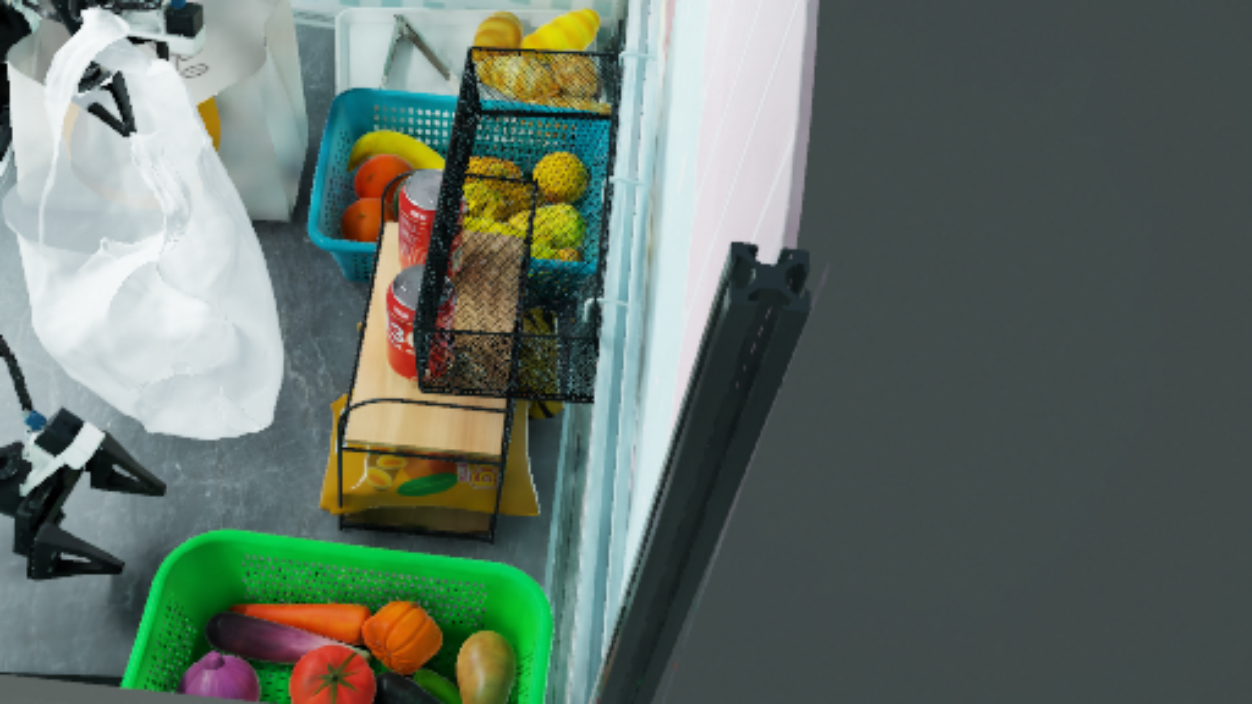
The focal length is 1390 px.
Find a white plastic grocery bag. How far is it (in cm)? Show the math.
Position in the image: (128, 279)
Endpoints: (78, 29), (187, 436)
Size in the image = sqrt((187 - 78)**2 + (436 - 29)**2) = 421 px
Actual size ~ 41.4 cm
Distance = focal length * actual size / size in the image = 1390 * 41.4 / 421 = 136.7 cm
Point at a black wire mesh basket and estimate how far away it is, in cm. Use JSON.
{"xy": [463, 135], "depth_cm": 131.4}
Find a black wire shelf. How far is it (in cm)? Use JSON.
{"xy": [458, 429], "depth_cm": 135.3}
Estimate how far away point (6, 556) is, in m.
1.393
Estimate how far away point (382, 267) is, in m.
1.460
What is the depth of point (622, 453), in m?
1.045
